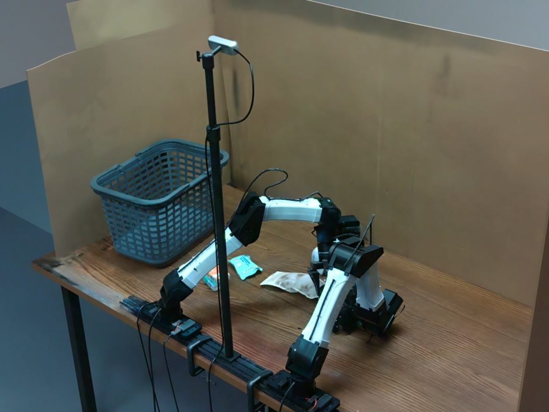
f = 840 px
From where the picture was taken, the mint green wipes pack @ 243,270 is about 2.72 m away.
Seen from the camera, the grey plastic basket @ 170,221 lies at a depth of 2.69 m.
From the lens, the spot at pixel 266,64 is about 2.88 m away.
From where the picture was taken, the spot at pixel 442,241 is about 2.66 m away.
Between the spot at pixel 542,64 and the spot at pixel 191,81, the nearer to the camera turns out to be the spot at pixel 542,64.
